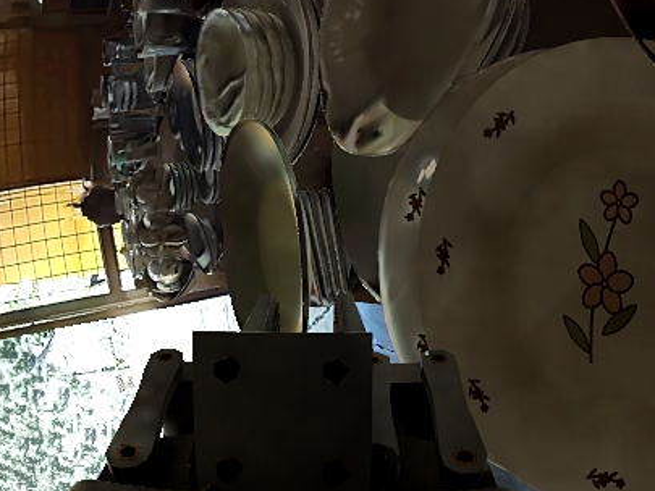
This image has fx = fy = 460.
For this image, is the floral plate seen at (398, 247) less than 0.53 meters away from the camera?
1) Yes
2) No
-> 1
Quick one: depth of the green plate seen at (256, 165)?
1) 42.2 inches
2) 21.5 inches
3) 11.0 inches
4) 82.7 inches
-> 3
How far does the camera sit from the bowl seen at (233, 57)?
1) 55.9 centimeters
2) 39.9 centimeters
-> 2
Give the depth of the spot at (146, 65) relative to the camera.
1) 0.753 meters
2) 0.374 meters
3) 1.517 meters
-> 1
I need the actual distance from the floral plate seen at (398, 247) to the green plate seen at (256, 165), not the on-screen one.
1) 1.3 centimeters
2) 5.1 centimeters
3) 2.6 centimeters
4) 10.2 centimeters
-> 4
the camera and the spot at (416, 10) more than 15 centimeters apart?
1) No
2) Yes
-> 2
